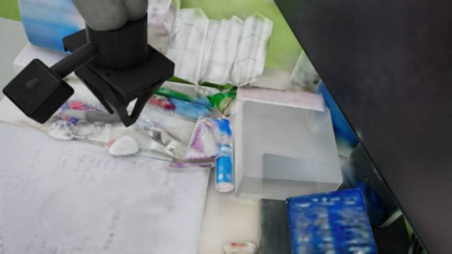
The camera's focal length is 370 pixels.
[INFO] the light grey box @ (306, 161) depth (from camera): 464 mm
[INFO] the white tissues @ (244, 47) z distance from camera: 531 mm
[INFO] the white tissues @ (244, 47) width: 141 mm
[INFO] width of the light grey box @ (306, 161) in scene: 135 mm
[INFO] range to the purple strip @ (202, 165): 492 mm
